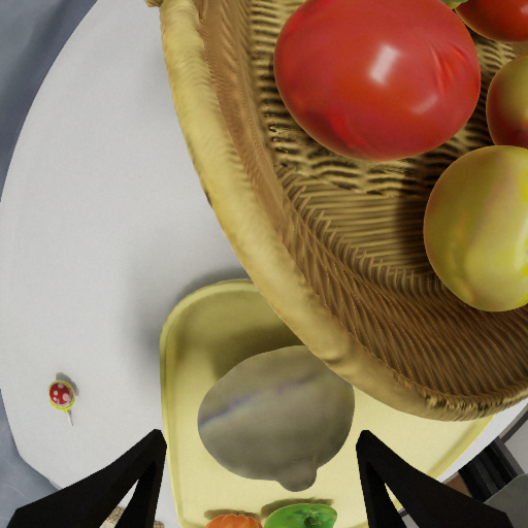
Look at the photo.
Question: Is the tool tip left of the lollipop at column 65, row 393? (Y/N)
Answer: N

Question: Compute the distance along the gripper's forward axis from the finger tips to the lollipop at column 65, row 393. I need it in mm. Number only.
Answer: 41

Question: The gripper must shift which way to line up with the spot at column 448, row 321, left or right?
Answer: right

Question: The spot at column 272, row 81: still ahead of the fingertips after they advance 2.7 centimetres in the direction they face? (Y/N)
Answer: Y

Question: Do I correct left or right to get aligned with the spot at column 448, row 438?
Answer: right

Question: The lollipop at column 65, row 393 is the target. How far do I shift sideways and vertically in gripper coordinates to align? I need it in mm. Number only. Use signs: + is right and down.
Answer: [-155, 35]

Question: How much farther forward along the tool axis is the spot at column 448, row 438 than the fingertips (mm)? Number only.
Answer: 51

